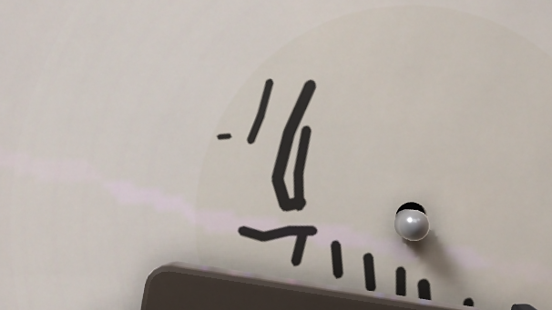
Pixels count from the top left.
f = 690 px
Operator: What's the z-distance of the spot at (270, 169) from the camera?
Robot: 6 inches
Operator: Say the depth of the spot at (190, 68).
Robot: 6 inches
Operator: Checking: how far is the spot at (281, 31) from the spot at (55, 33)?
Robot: 2 inches
